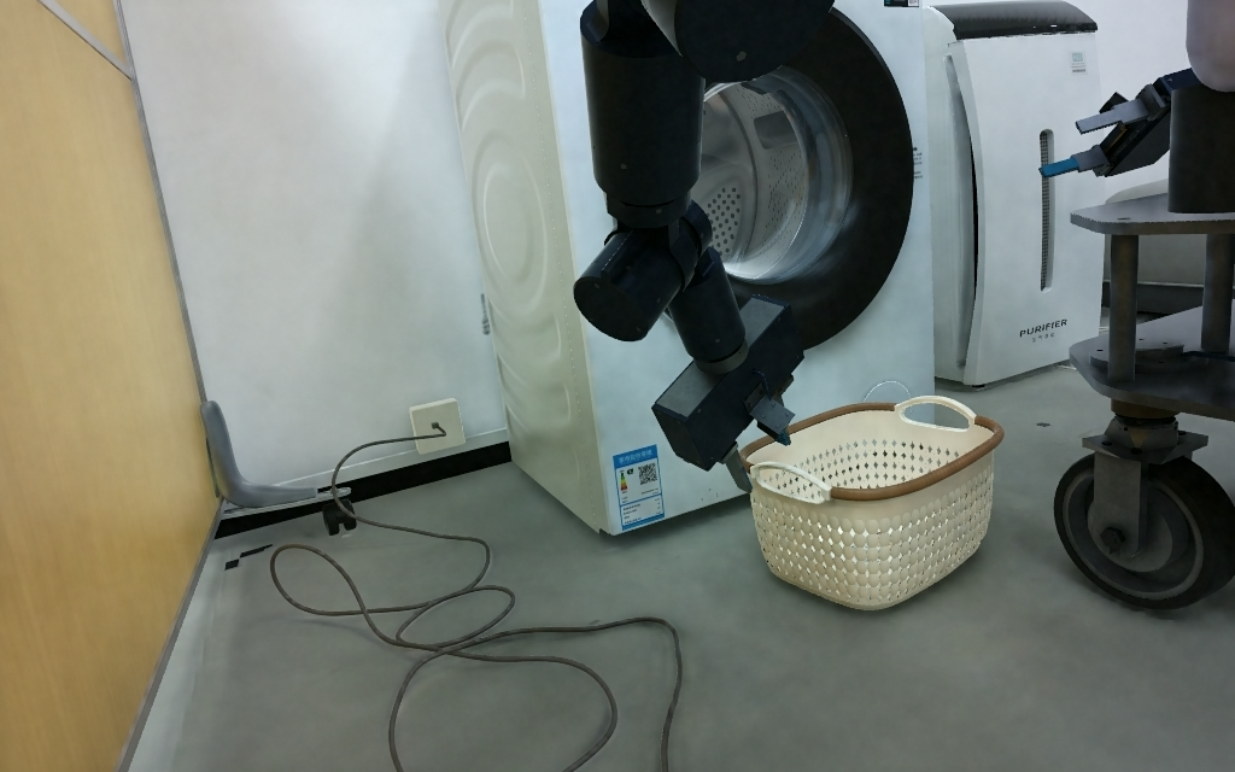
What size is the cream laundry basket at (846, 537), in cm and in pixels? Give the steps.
Physical span ≈ 28.1 cm
Edges: (756, 530), (993, 479)
Span in the image = √((993 - 756)² + (530 - 479)²) = 242 px
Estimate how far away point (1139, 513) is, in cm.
72.4
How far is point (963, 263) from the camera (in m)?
1.491
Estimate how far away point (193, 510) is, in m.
1.036
